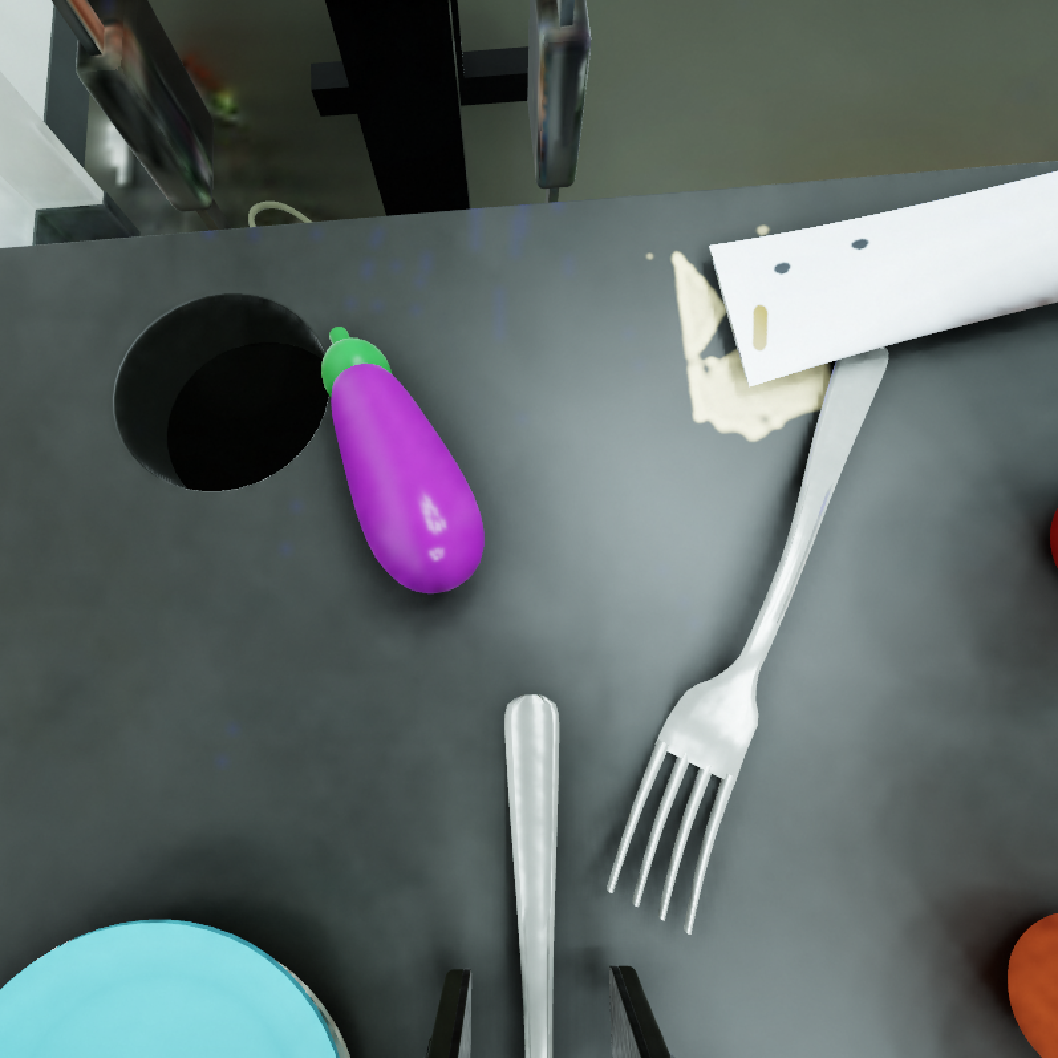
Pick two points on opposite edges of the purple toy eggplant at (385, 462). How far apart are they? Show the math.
Physical size ~ 2.8 cm
Opposite edges: (348, 481), (439, 435)
Size in pixels = sqrt((439 - 348)**2 + (481 - 435)**2) = 102 px
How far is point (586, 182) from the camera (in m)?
1.04
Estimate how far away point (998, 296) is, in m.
0.14
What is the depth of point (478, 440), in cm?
15.7
